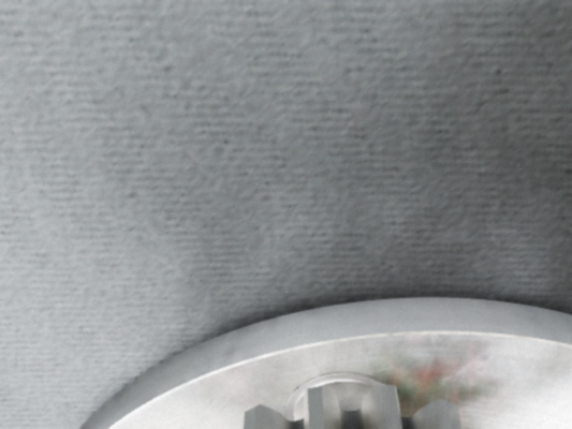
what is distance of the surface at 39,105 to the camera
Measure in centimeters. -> ~9.5cm
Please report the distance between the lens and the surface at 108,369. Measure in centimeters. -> ~12.2cm
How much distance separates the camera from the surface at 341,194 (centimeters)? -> ~10.3cm
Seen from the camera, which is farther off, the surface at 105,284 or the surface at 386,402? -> The surface at 105,284
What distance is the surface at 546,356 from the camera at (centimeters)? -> ~11.0cm
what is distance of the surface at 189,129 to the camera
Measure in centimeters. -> ~9.7cm
